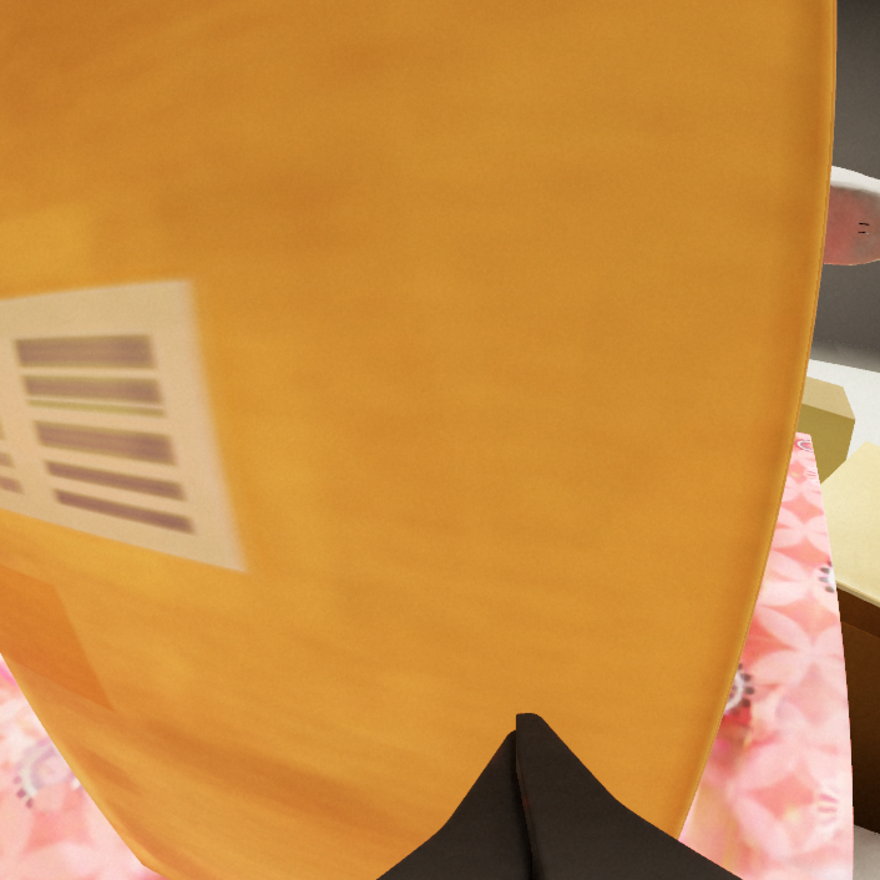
fingers to pixel (306, 431) forward along the tool axis (mm):
20
pixel (365, 494) distance from viewpoint (mm):
93
pixel (306, 431) in-plane end effector correction (mm; positive means right and up):
[-32, +42]
forward reach from the fingertips to pixel (324, 119) (mm):
8
vertical fingertip jog to pixel (365, 494) in wrist frame (mm; positive means up):
+32
